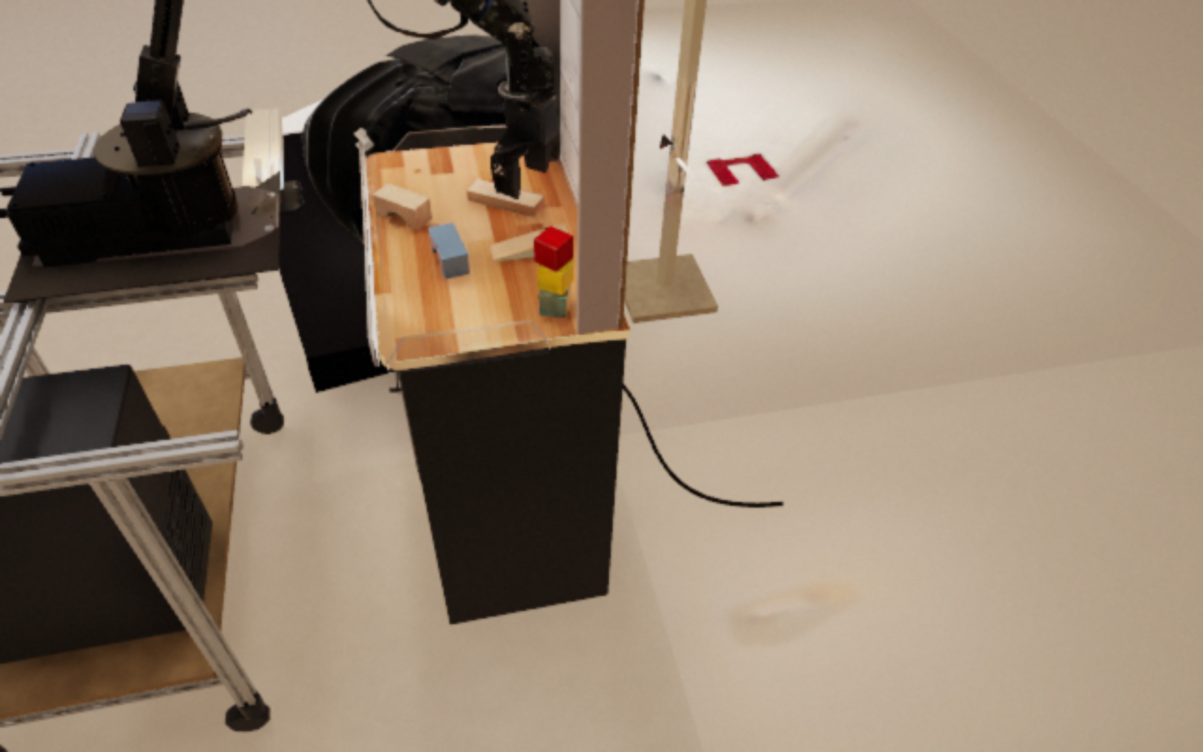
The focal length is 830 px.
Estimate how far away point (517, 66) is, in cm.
80.6
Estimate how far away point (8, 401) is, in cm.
74.0
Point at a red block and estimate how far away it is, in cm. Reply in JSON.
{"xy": [553, 243], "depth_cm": 82.1}
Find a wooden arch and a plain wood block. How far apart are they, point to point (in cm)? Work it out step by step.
Wooden arch: at (408, 211), depth ≈ 96.0 cm
Plain wood block: at (523, 205), depth ≈ 99.4 cm
Gap across the image ≈ 13.0 cm
Depth gap = 99.4 - 96.0 = 3.4 cm
Distance = √(gap across the image² + depth gap²) = √(13.0² + 3.4²) = 13.4 cm
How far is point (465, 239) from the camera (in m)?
0.966
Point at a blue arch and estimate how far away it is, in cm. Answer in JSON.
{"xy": [455, 262], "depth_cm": 90.2}
